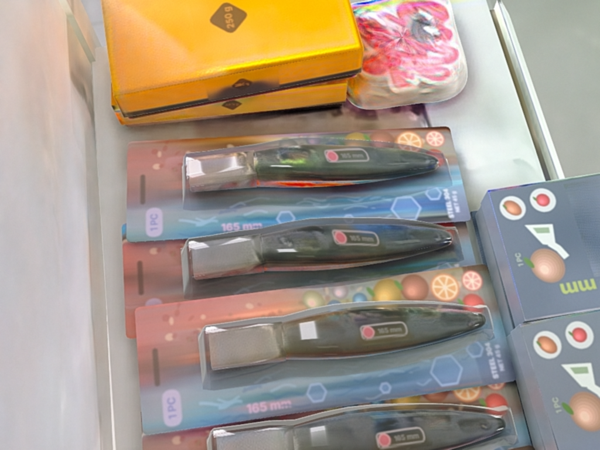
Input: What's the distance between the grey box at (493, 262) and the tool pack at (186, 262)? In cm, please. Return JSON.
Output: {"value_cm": 18.6}
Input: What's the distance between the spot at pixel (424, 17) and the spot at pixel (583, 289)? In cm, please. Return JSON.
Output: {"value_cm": 23.3}
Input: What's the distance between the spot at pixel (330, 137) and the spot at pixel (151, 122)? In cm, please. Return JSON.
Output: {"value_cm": 13.2}
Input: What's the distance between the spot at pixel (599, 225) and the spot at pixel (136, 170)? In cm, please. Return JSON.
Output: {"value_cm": 28.6}
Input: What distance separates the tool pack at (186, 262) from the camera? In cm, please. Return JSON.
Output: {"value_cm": 41.0}
